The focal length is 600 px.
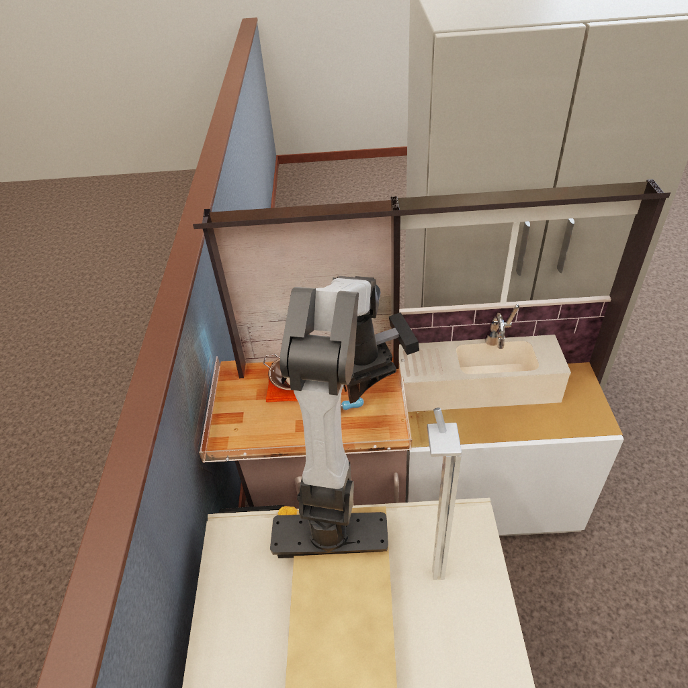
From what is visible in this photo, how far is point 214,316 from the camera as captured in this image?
146.9 cm

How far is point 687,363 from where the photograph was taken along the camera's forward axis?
1.951m

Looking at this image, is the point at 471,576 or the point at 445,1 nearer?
the point at 471,576

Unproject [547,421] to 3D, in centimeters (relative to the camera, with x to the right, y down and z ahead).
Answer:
(44.4, 16.9, 130.4)

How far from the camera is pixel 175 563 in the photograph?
3.446 feet

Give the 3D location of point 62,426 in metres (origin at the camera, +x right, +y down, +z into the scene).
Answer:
(-0.899, 0.265, 1.903)

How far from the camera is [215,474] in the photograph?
1.375 m

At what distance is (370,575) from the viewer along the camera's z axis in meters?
0.981

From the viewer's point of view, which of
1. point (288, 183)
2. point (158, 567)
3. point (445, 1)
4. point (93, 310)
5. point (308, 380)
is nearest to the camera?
point (308, 380)

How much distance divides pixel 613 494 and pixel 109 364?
5.453ft

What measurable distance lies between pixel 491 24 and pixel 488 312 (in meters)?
0.561

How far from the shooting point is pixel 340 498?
3.040ft

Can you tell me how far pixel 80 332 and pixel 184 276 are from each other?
115.7 centimetres

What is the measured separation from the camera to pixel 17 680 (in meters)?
1.363

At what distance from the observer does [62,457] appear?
1.816 metres

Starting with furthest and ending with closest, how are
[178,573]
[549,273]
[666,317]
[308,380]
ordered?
1. [666,317]
2. [549,273]
3. [178,573]
4. [308,380]

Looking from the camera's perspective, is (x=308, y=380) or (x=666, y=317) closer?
(x=308, y=380)

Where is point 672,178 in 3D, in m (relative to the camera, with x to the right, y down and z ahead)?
(0.721, -0.363, 1.309)

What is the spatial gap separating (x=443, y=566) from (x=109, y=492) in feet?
1.779

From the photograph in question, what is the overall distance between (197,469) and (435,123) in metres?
0.857

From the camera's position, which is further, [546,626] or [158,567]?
[546,626]

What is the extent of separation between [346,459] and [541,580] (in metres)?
0.813

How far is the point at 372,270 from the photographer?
3.965 feet
